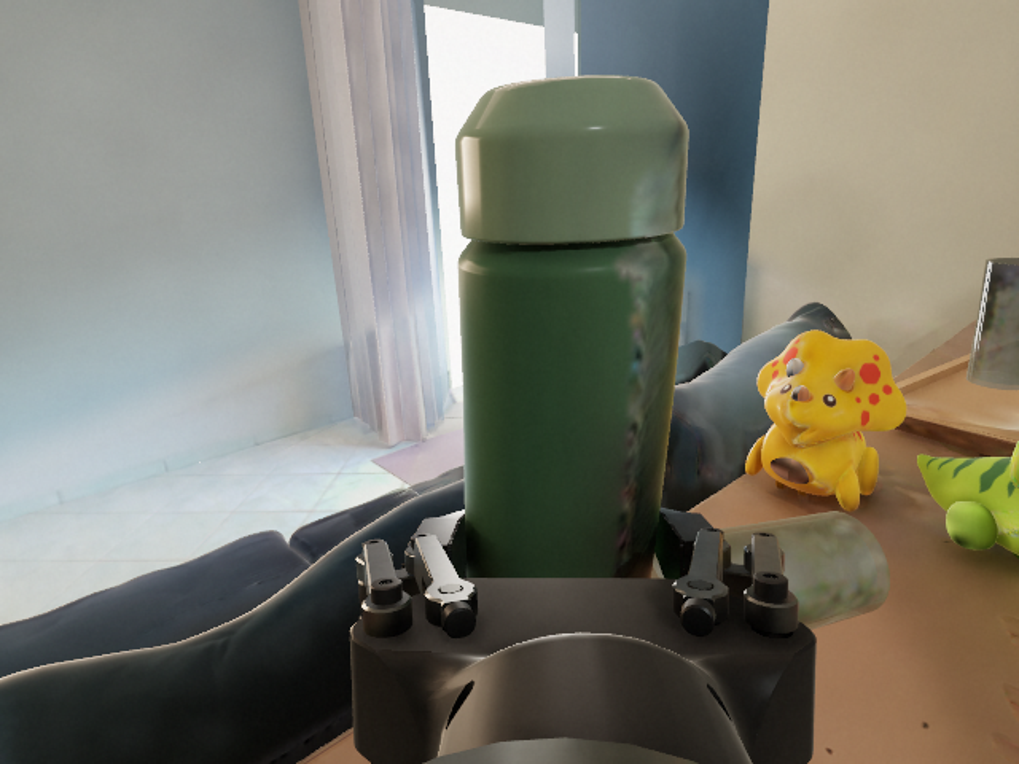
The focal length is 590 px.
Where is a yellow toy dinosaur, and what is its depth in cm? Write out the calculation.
Location: (828, 393)
Edge pixels: (799, 493), (850, 340)
Span in pixels = sqrt((850 - 799)^2 + (493 - 340)^2) = 161 px
Real span: about 12.5 cm
Distance from the camera = focal length * real span / span in pixels = 590 * 12.5 / 161 = 45.8 cm
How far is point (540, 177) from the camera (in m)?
0.141
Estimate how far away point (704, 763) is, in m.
0.068
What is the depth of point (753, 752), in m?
0.101
